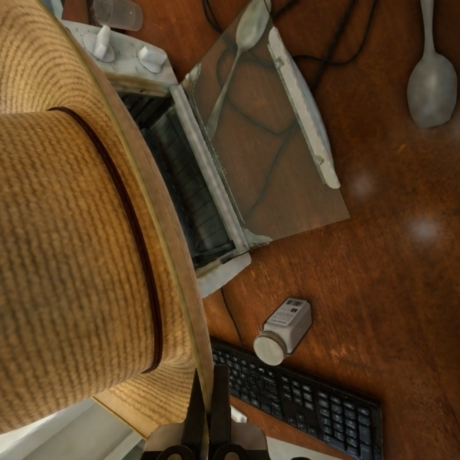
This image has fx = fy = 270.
How far does the arm still need to advance before the fingertips are even with the silver spoon near column 435, row 103 (meters)? 0.170 m
How far does the arm still need to advance before the fingertips are even with the glass jar near column 286, row 321 (meters)? 0.224 m
What two moves in the plane normal to the approach direction would put the TCP in line with the silver spoon near column 435, row 103 (meters)? 0.203 m right; 0.157 m up
